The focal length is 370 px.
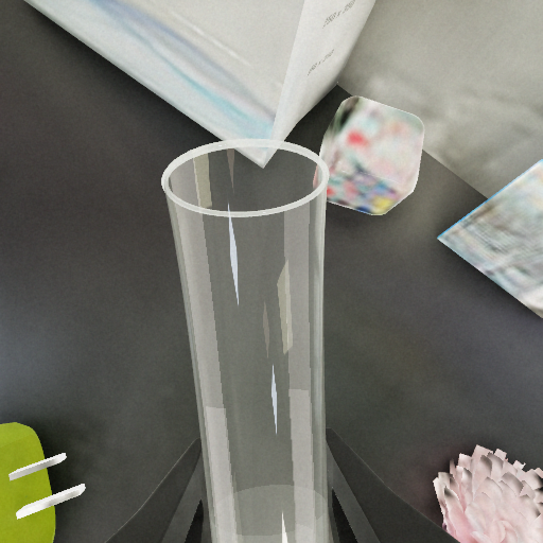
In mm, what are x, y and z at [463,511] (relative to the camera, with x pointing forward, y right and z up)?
(170, 89, -112)

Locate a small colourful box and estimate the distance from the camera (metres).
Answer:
(370, 172), 0.179 metres

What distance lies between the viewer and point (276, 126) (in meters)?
0.175

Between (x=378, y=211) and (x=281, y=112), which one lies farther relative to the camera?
(x=378, y=211)

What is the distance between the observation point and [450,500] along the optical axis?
17.4cm

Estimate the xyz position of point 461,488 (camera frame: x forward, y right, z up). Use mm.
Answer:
(177, 92, -105)

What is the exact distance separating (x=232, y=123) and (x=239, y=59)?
4.7cm

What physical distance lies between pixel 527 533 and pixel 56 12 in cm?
33.3

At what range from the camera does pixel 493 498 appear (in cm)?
16.4

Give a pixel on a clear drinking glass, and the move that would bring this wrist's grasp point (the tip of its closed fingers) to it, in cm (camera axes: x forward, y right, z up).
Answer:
[242, 379], offset (-2.4, -0.5, 2.7)

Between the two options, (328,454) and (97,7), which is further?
(97,7)

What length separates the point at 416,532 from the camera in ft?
0.190

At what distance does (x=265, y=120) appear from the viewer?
16.6 centimetres

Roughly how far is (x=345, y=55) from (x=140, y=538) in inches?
8.76

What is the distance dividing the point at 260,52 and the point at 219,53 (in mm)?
22

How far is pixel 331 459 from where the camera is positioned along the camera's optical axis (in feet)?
0.288

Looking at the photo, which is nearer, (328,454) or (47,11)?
(328,454)

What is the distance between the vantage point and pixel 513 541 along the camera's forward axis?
0.496ft

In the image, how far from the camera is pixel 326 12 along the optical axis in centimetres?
14.1
